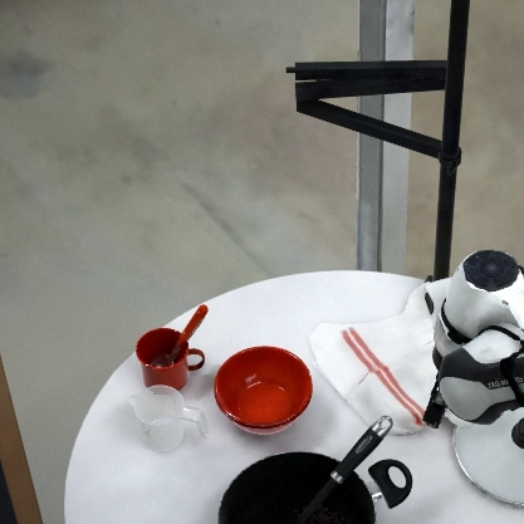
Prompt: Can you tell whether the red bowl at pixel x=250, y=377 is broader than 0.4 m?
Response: nope

